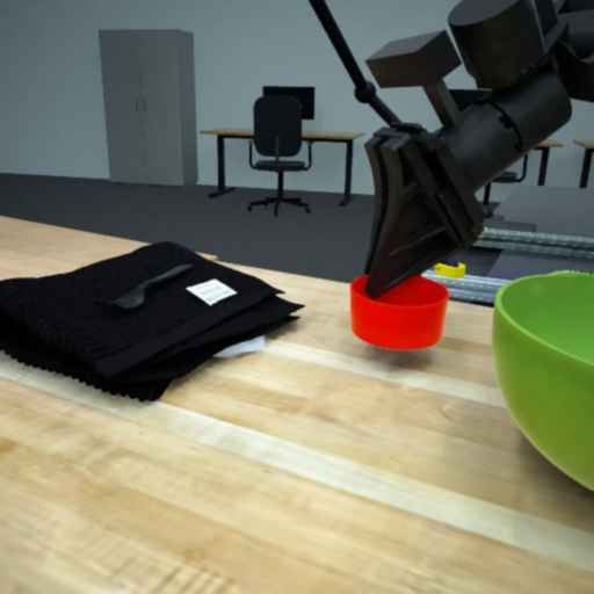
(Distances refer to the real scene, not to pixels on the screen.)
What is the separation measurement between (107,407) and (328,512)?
171 millimetres

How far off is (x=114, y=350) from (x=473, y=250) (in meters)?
0.788

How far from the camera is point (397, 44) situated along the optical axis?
17.71 inches

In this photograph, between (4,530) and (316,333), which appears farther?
(316,333)

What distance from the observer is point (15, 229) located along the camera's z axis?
861 mm

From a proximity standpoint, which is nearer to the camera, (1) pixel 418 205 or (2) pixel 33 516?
(2) pixel 33 516

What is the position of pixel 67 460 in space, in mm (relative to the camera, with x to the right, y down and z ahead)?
(-127, 91, 337)

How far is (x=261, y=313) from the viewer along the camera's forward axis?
50.8cm

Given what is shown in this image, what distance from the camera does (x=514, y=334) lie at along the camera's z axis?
29.1 centimetres

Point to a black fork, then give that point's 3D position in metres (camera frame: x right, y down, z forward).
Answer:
(129, 301), at (-0.132, 0.003, 0.477)

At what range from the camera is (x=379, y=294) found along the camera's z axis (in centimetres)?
48.4

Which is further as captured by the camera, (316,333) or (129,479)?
(316,333)

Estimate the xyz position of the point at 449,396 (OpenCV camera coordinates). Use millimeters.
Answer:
(105, 68, 417)

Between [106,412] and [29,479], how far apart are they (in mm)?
74

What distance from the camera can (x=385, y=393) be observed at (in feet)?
1.373

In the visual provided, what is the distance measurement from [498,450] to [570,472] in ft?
0.221

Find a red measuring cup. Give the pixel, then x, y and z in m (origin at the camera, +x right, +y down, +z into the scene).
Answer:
(421, 313), at (0.088, 0.012, 0.426)

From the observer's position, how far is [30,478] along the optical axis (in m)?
0.320

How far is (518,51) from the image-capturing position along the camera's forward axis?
0.418 metres
